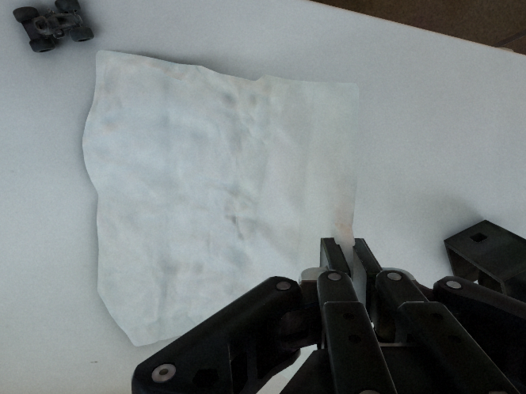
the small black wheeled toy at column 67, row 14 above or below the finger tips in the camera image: above
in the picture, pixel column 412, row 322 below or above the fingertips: below
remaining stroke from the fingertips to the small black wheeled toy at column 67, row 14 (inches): 3.0
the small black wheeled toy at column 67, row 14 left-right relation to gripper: left
